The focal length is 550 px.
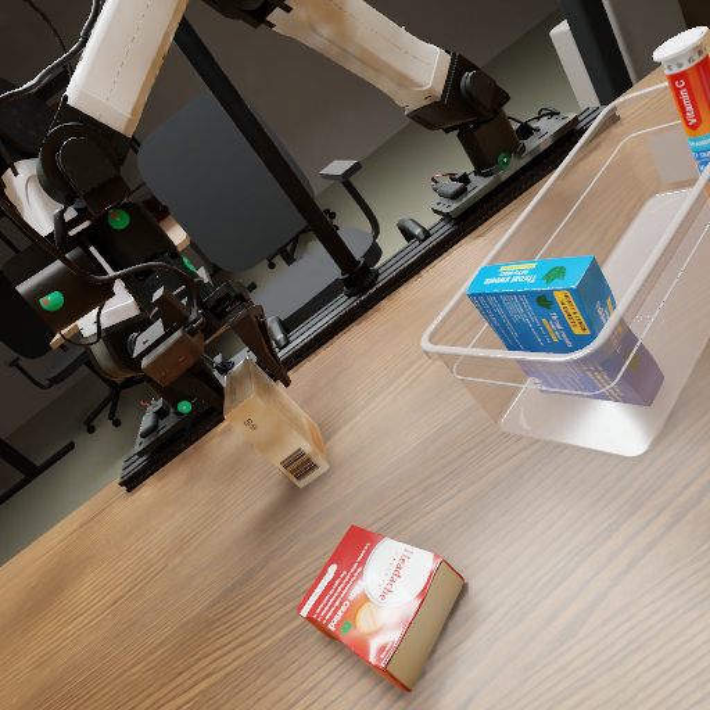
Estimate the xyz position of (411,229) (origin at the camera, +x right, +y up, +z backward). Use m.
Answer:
(0.075, 0.168, -0.741)

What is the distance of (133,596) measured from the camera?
1.772ft

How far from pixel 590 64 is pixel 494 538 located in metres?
1.476

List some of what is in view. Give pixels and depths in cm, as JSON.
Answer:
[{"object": "plaster box", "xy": [253, 408], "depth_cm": 46.5}]

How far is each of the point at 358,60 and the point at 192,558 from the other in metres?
0.530

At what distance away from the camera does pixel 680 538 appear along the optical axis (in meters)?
0.283

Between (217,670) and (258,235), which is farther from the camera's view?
(258,235)

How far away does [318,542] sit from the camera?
17.38 inches

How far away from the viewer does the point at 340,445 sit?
1.720ft

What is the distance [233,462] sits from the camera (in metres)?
0.624

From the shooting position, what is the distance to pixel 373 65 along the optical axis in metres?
0.584

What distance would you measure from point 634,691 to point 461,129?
0.619 meters

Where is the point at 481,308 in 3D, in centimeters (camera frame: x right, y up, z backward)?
(8.3, 3.0, -36.3)

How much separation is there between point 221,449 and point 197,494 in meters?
0.065

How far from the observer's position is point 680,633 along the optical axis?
0.829ft

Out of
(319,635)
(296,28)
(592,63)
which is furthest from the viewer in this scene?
(592,63)

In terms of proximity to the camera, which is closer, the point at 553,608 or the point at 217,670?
the point at 553,608

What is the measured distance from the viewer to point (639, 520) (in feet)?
0.991
